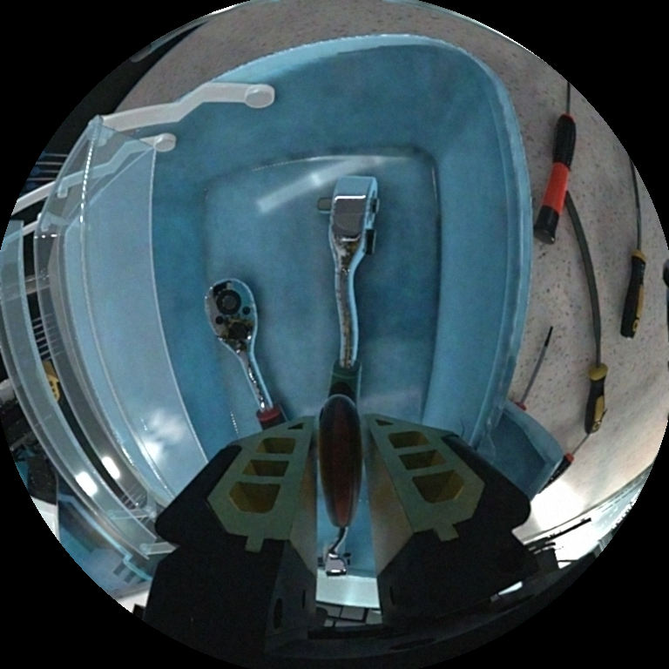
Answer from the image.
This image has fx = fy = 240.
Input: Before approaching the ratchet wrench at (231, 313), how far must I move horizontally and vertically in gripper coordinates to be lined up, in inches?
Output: left by 2.2; up by 1.3
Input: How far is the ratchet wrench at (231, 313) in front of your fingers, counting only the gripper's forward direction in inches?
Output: 1.7
